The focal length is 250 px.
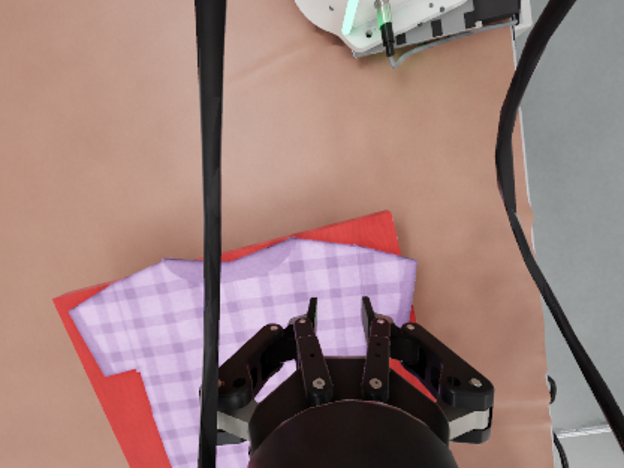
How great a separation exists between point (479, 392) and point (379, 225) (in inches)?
7.33

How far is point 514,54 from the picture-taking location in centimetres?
28.3

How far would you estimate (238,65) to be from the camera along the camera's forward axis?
1.046 feet

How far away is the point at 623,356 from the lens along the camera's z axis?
114.9 centimetres

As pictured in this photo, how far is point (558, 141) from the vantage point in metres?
0.94

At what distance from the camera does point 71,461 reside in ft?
1.67

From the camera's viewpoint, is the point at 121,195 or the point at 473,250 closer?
the point at 473,250

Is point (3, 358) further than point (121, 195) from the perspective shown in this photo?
Yes

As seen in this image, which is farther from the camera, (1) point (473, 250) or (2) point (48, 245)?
(2) point (48, 245)

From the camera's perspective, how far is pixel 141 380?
0.36m

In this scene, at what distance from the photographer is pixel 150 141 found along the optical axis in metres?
0.36

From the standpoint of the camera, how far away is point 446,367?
0.13 meters

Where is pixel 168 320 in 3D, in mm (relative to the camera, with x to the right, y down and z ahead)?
(-172, 101, 328)

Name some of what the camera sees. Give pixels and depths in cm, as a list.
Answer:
- board [142,431]: 37.9 cm

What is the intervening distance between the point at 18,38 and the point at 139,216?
0.28 meters

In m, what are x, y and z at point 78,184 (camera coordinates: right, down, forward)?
(-0.334, -0.077, 0.382)

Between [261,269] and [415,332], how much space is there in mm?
192

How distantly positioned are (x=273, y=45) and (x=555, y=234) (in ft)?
4.61
